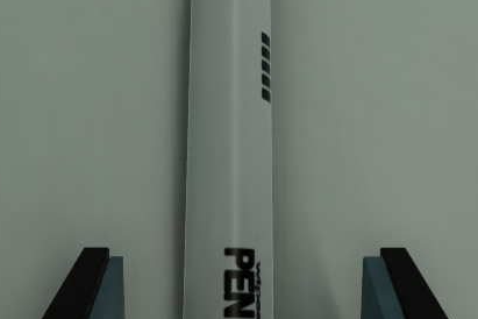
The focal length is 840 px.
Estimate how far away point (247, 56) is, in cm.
16.4
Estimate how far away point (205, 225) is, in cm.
15.2
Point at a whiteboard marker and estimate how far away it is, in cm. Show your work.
Pixel: (240, 288)
Edges: (186, 208), (272, 208)
Size in the image = 272 − 186 = 86 px
Real size ≈ 1.6 cm
Depth = focal length × real size ÷ size in the image = 840 × 1.6 ÷ 86 = 15.6 cm
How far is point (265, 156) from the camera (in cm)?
16.0
